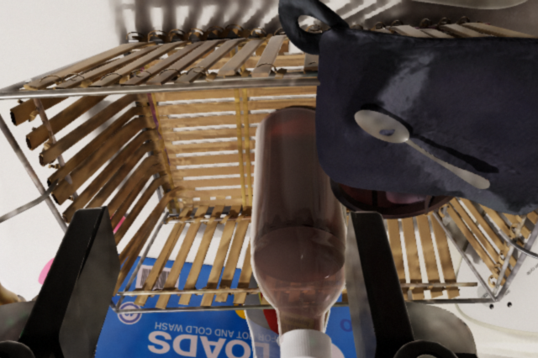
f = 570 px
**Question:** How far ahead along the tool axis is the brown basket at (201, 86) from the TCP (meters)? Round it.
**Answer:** 0.15 m

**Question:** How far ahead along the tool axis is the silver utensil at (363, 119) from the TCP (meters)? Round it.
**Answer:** 0.15 m

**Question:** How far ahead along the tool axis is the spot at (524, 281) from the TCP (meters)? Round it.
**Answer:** 0.22 m

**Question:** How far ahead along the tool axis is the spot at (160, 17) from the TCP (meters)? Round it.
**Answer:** 0.25 m

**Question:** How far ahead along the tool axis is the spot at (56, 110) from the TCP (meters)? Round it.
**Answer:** 0.27 m

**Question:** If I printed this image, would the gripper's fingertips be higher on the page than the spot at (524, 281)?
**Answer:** yes

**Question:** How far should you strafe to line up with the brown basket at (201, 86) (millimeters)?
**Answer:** left by 27 mm

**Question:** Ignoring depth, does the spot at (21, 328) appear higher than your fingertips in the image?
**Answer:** no

